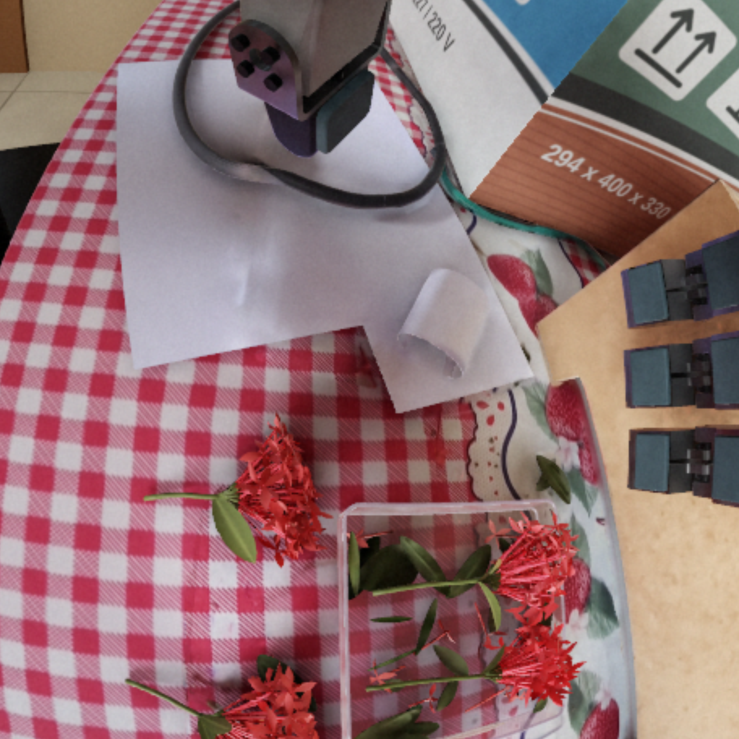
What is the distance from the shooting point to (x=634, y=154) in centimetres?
25.0

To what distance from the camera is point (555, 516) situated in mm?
204

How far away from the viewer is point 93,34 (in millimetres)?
1032

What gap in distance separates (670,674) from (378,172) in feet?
1.136

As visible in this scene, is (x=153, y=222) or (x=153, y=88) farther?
(x=153, y=88)

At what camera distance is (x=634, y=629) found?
0.188m

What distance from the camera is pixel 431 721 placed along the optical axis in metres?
0.154

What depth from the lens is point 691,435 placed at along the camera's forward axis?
14.1 cm

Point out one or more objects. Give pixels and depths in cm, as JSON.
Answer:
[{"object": "green leaf cuttings", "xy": [404, 559], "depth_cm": 18.0}, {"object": "curled white paper strip", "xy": [459, 321], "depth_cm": 22.6}, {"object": "black cable", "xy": [339, 196], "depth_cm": 23.6}, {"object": "red flower sprig", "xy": [245, 501], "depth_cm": 16.4}]

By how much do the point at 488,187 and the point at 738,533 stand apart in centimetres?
26.0

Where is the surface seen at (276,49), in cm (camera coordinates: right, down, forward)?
(-1.8, -6.1, 7.0)

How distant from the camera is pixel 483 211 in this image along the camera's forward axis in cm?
29.5

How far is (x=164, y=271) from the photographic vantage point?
0.647ft

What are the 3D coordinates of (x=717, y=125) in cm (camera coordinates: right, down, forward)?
(24.0, -16.5, 21.3)

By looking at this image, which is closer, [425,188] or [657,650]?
[657,650]

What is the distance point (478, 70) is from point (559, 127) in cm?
8.7

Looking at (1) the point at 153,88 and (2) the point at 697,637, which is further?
(1) the point at 153,88

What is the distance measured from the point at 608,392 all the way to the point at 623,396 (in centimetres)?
1.0
